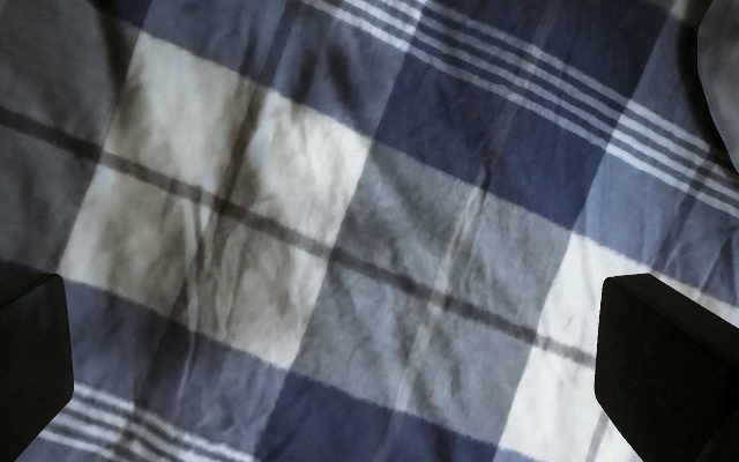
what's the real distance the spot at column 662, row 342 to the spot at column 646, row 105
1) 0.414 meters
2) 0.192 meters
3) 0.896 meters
1
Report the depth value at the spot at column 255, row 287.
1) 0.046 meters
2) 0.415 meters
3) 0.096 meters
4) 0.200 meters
2
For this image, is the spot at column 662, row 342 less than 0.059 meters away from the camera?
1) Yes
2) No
2
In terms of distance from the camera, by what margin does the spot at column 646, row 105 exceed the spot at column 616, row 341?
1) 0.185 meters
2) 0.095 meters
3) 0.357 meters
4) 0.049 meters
3
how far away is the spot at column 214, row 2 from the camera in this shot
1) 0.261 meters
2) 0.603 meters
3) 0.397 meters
3
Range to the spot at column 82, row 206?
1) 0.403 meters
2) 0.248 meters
1
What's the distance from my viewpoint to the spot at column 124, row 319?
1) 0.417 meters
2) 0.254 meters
1
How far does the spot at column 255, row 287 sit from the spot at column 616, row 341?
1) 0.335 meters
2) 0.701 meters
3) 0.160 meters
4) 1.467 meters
1
